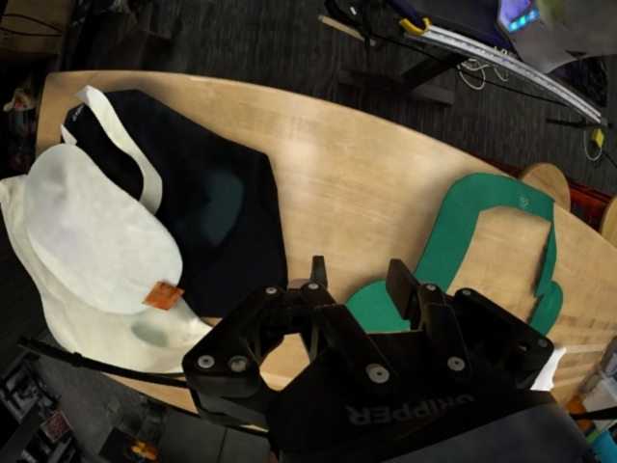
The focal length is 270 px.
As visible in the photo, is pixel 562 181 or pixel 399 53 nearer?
pixel 562 181

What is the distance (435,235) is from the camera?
10.44 inches

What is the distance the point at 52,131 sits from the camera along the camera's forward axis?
269 millimetres

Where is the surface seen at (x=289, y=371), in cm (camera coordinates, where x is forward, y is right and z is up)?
(38.8, -3.0, -22.3)

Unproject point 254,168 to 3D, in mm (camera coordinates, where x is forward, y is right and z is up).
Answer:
(278, -58, 67)

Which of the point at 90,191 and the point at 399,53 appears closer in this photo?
the point at 90,191

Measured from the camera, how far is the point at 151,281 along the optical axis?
0.976 ft

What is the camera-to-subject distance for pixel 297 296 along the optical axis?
0.390 feet

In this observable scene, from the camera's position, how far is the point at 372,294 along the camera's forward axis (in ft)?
1.04

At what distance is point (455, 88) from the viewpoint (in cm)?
113.2

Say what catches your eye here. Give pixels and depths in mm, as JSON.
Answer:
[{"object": "green felt strap", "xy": [442, 254], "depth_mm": 270}]

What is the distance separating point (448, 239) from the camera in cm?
26.4

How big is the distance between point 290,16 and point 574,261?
147.0cm

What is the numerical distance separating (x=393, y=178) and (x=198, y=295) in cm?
28.5

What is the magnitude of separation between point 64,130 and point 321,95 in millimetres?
1144

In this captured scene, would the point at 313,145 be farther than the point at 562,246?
No

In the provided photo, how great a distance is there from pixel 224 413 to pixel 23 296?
0.85m

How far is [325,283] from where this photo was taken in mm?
127
